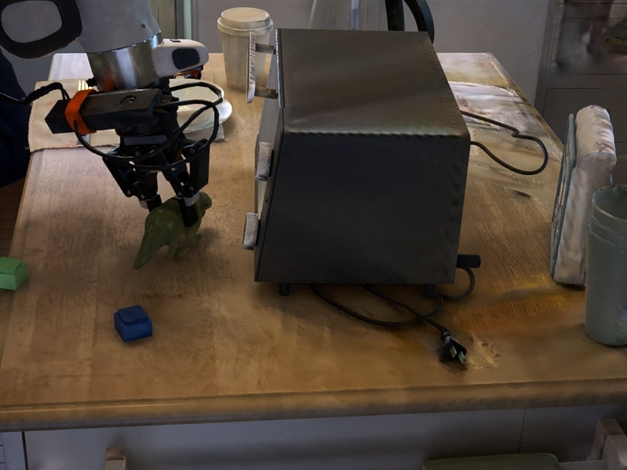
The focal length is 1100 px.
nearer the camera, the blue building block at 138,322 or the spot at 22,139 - the blue building block at 138,322
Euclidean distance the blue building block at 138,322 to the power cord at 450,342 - 330 mm
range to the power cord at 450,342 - 1150 mm
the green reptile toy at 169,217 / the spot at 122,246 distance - 96 mm
